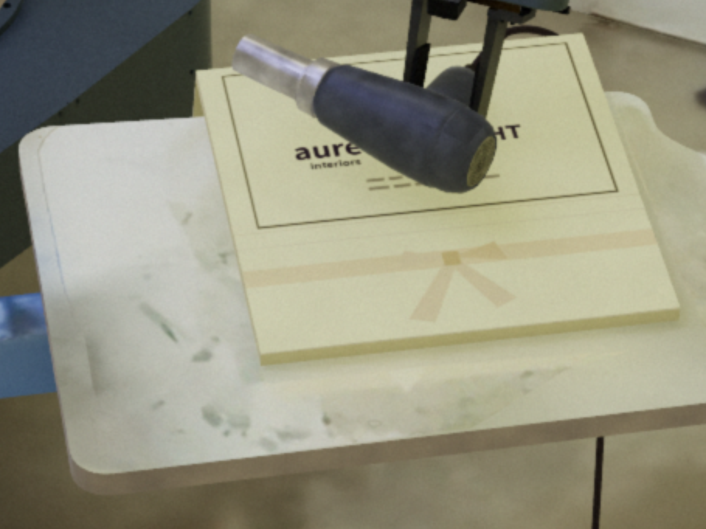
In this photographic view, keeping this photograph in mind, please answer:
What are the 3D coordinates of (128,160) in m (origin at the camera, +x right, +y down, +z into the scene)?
(-0.168, -0.077, 3.021)

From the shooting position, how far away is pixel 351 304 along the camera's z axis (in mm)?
2874

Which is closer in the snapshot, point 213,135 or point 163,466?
point 163,466

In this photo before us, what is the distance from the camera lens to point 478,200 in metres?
2.967

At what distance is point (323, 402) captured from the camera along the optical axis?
9.233 ft

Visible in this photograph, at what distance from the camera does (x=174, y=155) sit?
9.928 ft

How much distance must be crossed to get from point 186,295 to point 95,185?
0.145 meters

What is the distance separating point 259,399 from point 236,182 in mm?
227

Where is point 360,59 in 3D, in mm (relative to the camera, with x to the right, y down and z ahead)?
(6, -157, 3099)

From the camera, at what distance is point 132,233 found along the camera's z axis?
9.696 feet

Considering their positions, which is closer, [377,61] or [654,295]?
[654,295]

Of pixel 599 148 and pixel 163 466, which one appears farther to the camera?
pixel 599 148

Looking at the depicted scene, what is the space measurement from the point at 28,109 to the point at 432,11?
45.02 inches

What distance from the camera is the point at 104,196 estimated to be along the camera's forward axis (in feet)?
9.805

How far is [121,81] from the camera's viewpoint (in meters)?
4.090

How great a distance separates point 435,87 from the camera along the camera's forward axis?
299.4 cm

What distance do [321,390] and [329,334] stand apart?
0.046 m
